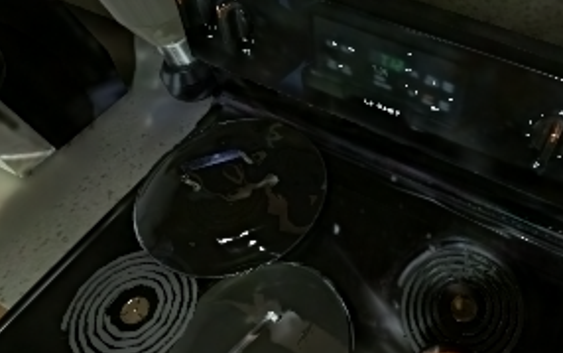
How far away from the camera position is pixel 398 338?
56.1 cm

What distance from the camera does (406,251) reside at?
0.629 meters

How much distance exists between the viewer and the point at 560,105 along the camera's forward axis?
394 mm

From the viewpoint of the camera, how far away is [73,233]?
87.8 centimetres

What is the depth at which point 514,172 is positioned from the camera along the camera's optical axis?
0.489 m

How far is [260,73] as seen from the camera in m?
0.719

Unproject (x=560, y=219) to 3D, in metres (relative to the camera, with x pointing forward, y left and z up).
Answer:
(0.542, -0.447, -0.069)

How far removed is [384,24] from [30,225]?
0.735 m

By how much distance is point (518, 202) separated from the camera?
1.890ft

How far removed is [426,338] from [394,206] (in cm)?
22.7

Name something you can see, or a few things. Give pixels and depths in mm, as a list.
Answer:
- glass lid [250, 168]: 727 mm

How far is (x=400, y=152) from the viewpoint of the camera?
68.4cm

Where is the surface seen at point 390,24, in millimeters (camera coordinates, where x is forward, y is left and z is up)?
(493, -145, 190)
